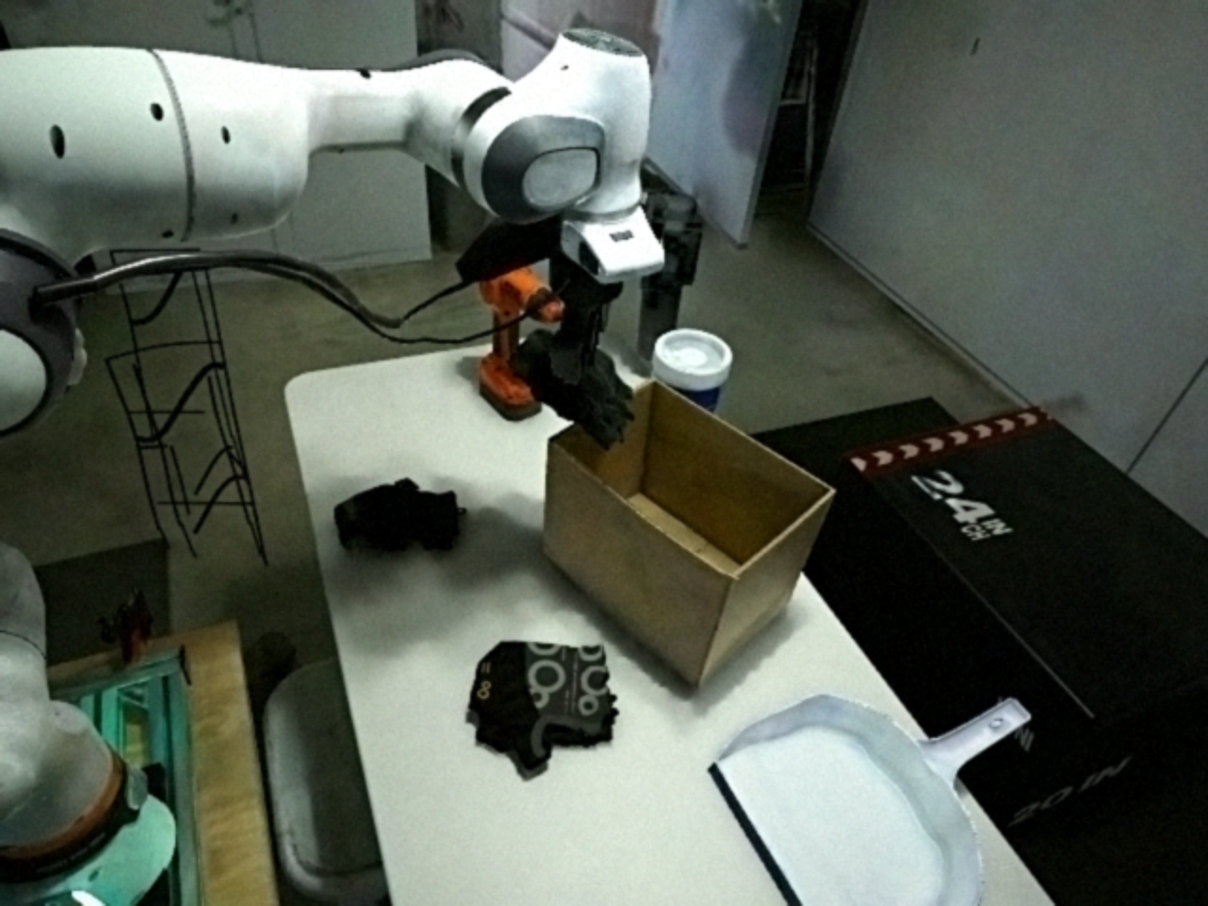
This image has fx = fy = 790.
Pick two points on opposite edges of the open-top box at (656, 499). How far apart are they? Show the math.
Actual size: about 35.2 cm
Edge pixels: (568, 426), (785, 605)
Apparent size = sqrt((785 - 568)^2 + (605 - 426)^2) = 281 px
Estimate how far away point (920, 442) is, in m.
1.93
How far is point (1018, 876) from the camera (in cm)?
81.1
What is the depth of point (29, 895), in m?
0.72
